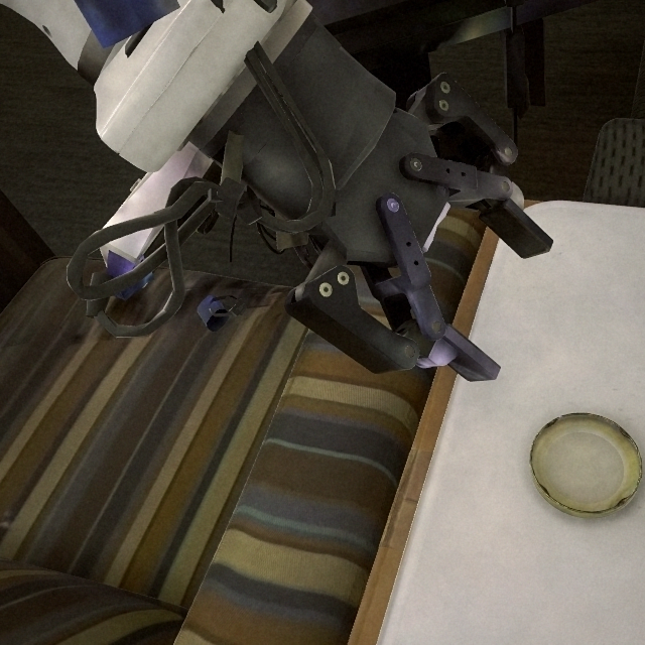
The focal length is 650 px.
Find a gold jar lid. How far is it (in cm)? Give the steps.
Location: (582, 461)
Endpoints: (531, 447), (639, 483)
Apparent size = √((639 - 531)² + (483 - 447)²) = 114 px
True size ≈ 6.7 cm
Depth = focal length · true size / apparent size = 650 · 6.7 / 114 = 38.2 cm
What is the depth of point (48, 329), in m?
0.89
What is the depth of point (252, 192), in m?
0.20
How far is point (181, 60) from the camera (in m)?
0.19
